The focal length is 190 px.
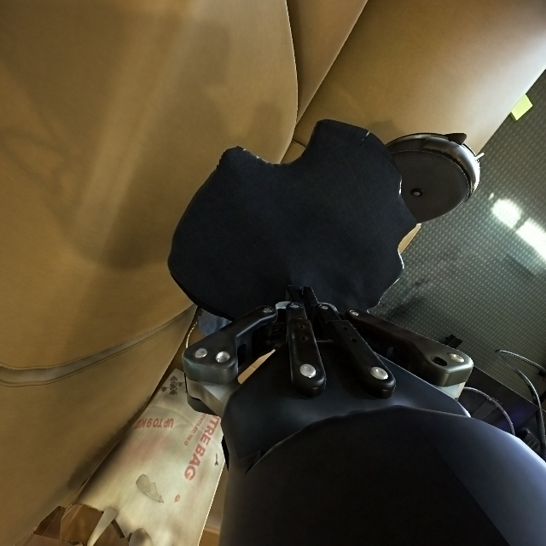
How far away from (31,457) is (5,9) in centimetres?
57.6

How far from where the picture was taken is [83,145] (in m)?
0.182

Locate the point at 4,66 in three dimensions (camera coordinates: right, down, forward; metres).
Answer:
(-0.233, -0.180, 0.166)

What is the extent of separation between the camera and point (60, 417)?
1.050 feet

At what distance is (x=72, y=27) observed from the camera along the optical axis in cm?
16.0

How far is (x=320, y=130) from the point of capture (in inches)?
6.61

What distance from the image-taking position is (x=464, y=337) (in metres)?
1.284

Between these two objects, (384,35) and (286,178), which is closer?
(286,178)

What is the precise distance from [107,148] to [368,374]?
28.0 cm

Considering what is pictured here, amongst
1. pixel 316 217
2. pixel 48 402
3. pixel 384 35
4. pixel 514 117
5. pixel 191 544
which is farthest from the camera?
pixel 514 117

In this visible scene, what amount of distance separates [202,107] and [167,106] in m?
0.044

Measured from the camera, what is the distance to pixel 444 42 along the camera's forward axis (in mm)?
466

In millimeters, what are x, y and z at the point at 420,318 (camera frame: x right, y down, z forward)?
(947, 294, 1234)

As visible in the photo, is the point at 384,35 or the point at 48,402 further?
the point at 384,35

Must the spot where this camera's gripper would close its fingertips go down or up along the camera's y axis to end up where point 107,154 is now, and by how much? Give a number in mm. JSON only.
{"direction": "up", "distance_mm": 138}

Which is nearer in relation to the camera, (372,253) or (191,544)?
(372,253)

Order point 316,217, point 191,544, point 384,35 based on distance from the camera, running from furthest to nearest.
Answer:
point 384,35
point 191,544
point 316,217

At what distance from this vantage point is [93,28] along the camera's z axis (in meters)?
0.160

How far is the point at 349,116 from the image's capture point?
0.527 metres

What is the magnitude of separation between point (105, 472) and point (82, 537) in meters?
0.226

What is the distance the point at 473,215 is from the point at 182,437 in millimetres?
1659

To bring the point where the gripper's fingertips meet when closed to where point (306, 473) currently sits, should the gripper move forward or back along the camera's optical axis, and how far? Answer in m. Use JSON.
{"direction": "back", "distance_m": 0.140}

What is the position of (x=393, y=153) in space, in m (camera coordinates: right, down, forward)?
(0.267, -0.266, 0.425)

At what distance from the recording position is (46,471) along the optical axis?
1.193ft

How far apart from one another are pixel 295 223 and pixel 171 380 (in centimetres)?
73.1

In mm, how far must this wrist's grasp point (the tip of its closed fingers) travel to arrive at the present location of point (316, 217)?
73

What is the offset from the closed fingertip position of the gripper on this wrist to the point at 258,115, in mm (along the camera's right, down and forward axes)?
(-44, -267, 129)
